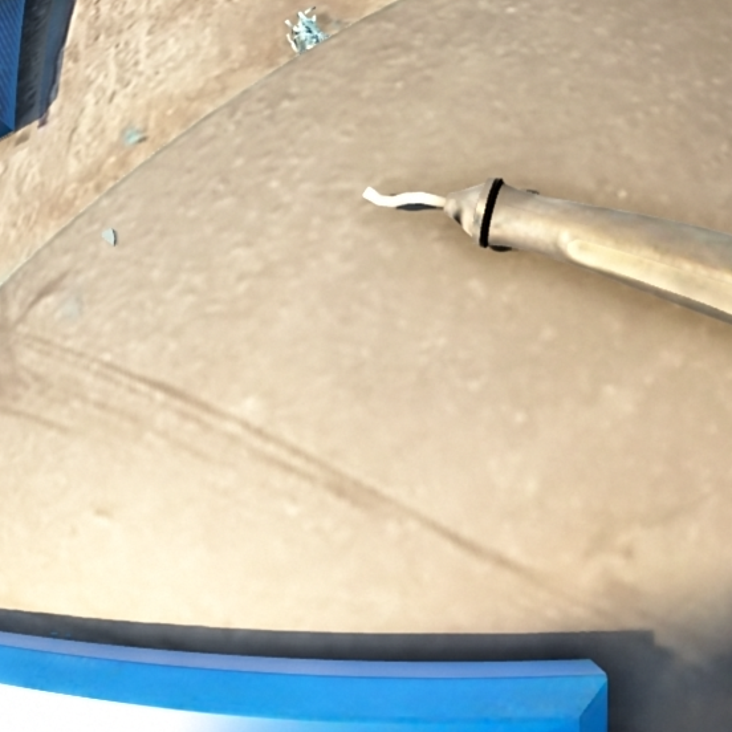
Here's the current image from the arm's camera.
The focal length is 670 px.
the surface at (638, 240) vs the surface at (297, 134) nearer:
surface at (638, 240)
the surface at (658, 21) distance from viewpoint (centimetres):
19.7
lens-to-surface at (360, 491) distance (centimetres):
16.9
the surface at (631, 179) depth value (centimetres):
18.2
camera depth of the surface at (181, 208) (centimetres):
20.2
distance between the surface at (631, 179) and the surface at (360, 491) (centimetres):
11.8
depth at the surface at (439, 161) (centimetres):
19.2
